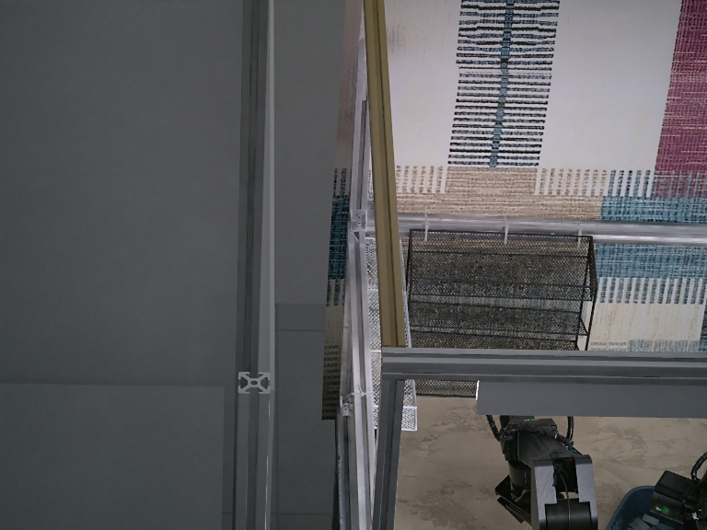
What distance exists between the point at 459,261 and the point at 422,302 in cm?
13.6

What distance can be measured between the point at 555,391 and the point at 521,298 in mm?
1073

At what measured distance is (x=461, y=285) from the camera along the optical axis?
14.246 feet

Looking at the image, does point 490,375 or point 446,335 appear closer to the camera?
point 490,375

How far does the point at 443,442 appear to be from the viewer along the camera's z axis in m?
4.512

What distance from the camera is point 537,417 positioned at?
4573 millimetres

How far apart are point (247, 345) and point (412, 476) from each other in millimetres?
381

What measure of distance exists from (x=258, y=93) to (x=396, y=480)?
1.021 meters

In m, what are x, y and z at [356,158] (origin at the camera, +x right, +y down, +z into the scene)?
(0.005, -0.180, 4.278)

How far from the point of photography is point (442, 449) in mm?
4498

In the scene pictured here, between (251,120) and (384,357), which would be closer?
(384,357)

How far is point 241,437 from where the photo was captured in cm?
321.2

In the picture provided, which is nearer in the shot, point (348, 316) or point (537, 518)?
point (537, 518)

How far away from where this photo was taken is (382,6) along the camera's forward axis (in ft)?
12.565

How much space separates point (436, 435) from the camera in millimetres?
4525

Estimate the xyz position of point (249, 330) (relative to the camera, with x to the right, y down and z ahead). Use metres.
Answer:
(-0.184, 0.117, 4.503)

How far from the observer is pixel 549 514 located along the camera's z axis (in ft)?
12.440
